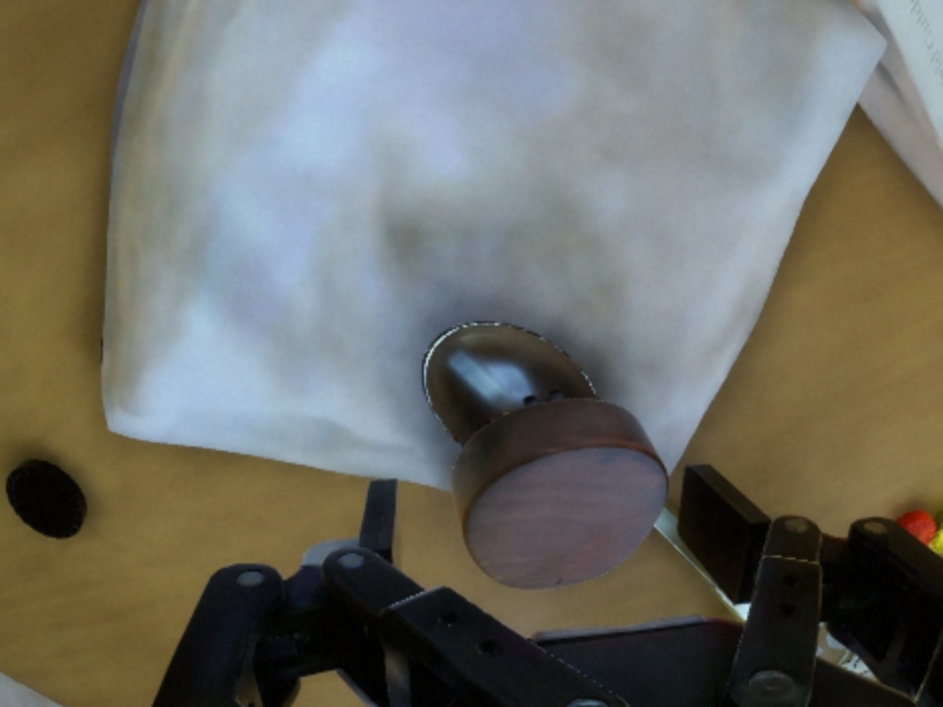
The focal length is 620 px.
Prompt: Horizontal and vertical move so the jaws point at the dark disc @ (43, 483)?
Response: Left by 6.2 inches, down by 0.2 inches

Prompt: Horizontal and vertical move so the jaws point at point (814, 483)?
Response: Right by 4.2 inches, down by 0.5 inches

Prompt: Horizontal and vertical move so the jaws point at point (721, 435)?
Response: Right by 2.4 inches, up by 0.4 inches

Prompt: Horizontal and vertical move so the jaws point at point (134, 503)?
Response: Left by 5.0 inches, down by 0.5 inches

